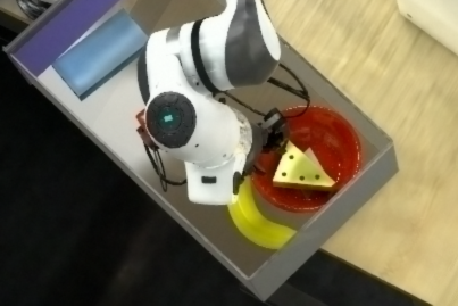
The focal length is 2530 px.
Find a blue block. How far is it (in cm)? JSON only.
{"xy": [118, 38], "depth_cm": 367.0}
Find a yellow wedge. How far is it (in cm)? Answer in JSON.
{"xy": [298, 174], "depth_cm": 354.8}
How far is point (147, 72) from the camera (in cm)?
324.1
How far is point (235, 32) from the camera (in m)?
3.202
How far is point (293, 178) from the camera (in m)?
3.545
